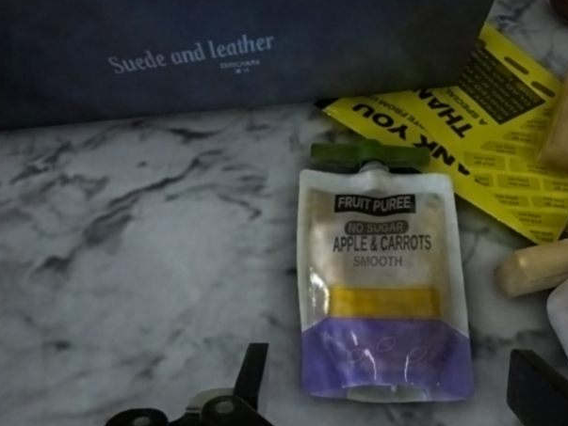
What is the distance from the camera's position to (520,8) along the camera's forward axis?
298 millimetres

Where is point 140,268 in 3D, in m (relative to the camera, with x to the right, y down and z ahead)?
(-0.069, 0.027, 0.211)

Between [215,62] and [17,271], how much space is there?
0.458 ft

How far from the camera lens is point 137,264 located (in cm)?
21.2

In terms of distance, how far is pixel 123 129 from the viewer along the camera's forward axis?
0.254 m

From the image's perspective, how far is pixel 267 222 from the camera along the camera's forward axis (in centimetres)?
22.1

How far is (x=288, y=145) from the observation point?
0.245 meters

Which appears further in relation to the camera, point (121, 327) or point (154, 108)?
point (154, 108)

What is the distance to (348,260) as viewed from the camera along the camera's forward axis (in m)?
0.181

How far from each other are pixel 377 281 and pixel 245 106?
13.7 cm

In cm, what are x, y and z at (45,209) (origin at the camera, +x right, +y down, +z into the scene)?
(-12.3, -0.2, 22.9)

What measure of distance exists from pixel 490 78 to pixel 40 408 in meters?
0.295

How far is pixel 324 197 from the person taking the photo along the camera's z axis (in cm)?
20.8

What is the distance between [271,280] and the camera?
0.206 m

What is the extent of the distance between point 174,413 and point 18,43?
176 millimetres

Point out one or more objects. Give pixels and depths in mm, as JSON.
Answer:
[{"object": "fruit puree package", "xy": [350, 224], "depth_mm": 192}]

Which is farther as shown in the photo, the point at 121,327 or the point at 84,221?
the point at 84,221

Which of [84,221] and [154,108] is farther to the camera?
[154,108]
